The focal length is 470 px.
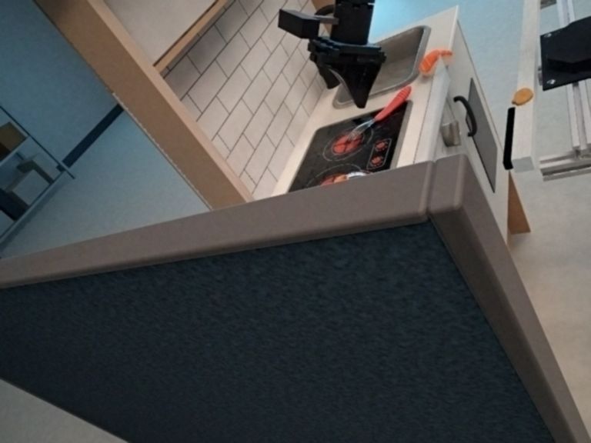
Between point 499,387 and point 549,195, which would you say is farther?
point 549,195

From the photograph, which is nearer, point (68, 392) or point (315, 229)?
point (315, 229)

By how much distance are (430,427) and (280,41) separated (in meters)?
0.72

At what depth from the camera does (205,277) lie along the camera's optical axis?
365 millimetres

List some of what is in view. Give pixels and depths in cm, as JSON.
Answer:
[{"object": "red handled fork", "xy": [401, 95], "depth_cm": 77.9}]

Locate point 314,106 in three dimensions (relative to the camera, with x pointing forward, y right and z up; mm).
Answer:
(980, 39, 240)

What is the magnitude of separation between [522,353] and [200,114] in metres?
0.54

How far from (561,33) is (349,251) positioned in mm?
515

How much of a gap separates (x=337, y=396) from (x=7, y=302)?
0.40m

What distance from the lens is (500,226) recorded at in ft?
3.33

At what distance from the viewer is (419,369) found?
0.39 m

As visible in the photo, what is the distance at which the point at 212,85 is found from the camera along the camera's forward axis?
732 millimetres

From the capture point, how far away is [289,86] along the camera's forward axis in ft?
3.00

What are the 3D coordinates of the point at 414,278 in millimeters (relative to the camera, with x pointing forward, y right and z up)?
(289, 73, -35)

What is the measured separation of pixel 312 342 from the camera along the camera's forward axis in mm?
405

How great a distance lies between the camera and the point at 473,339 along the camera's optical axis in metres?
0.33

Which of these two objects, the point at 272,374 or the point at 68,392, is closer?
the point at 272,374

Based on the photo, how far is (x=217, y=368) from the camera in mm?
530
